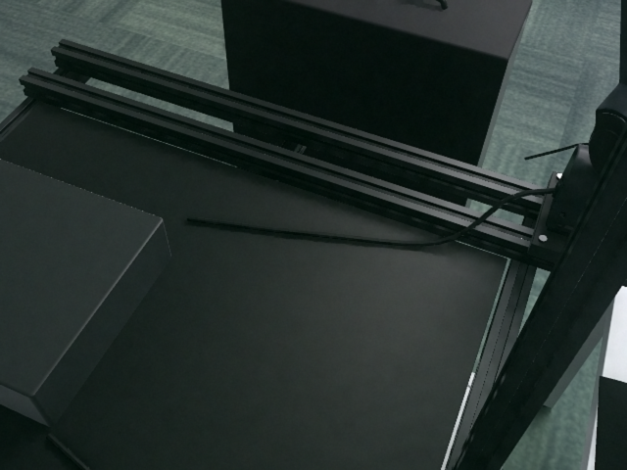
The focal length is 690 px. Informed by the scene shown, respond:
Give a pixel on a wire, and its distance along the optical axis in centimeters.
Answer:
(370, 240), 81.9 centimeters

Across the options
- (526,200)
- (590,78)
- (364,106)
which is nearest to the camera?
(526,200)

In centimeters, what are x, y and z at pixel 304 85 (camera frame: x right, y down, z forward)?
(-1.9, -30.0, 138.6)

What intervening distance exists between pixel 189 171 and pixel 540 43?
1804 millimetres

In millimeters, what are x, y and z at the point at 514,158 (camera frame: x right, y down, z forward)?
(581, -222, 1992)

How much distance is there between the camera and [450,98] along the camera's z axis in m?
1.26

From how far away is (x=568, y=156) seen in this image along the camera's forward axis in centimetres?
200.1

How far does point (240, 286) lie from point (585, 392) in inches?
42.05

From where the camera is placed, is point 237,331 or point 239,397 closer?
point 239,397

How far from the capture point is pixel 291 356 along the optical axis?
728mm

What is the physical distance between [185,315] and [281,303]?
10.6 centimetres

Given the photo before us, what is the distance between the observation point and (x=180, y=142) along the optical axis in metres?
0.92

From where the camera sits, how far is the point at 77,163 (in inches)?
35.24

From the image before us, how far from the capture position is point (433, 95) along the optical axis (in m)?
1.27

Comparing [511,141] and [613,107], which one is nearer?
[613,107]

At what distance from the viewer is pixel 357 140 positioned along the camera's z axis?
904mm

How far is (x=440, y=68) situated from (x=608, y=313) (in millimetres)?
584

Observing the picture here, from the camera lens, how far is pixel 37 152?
0.91m
